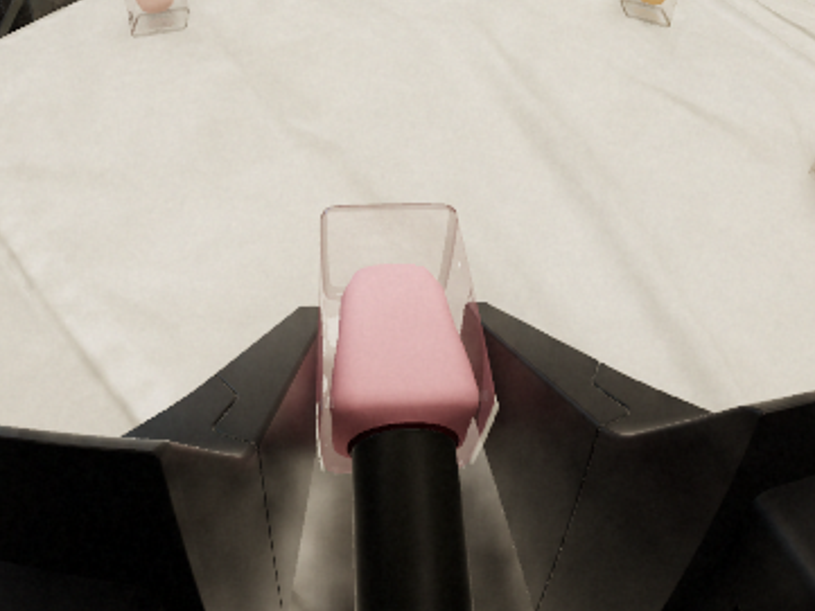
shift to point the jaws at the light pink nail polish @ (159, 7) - left by 0.091 meters; up by 0.069 meters
